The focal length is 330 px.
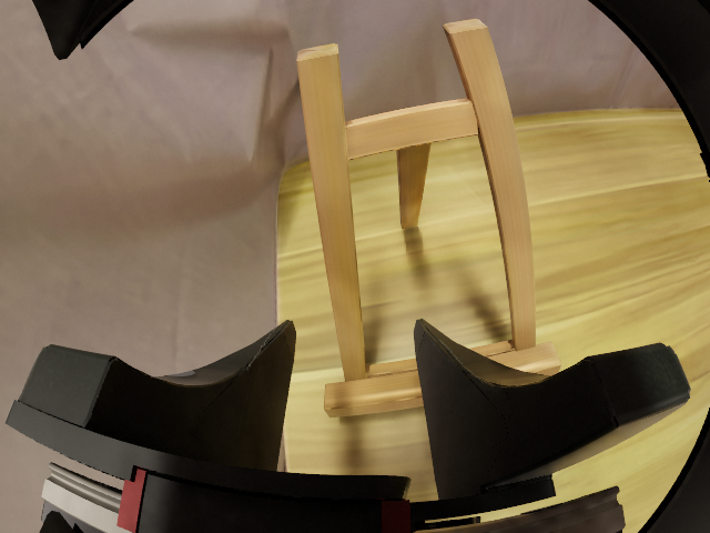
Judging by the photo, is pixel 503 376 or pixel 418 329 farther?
pixel 418 329

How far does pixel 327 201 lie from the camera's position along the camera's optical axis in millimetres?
160

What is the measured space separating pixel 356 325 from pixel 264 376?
0.12 metres

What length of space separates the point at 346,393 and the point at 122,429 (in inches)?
8.79

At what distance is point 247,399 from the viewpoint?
3.43 inches

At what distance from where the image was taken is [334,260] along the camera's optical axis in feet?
0.60

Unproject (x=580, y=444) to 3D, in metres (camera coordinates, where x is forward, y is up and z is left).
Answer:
(0.034, -0.024, -0.031)

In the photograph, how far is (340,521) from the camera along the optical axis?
0.03m

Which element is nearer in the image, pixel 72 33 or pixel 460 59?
pixel 72 33

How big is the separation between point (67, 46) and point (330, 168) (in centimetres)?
14.5

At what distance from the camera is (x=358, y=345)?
22.7 cm

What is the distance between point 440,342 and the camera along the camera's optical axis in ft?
0.35

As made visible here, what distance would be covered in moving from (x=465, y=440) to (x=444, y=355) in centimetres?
2.9

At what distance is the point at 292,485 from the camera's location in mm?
26

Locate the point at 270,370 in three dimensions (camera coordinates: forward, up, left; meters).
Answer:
(0.109, -0.036, 0.030)

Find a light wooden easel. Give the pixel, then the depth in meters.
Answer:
[362, 140], 0.143 meters

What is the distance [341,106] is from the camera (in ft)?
0.43

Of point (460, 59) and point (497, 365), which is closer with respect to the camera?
point (497, 365)
